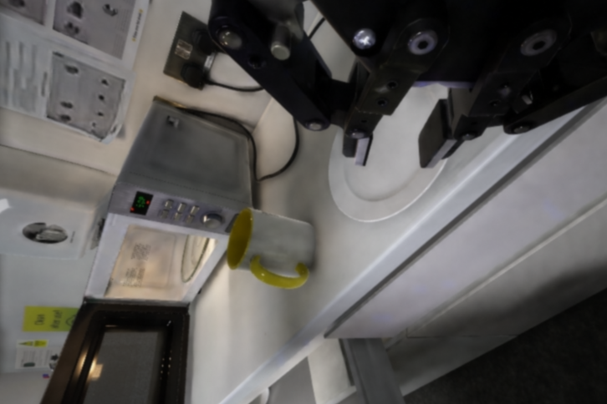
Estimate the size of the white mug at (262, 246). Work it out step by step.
Real span ≈ 12.3 cm
Edge pixels: (229, 238), (312, 260)
Span in the image = sqrt((312 - 229)^2 + (260 - 238)^2) = 86 px
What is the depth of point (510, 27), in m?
0.063
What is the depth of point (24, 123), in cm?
63.2
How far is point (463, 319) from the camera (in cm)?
53.5
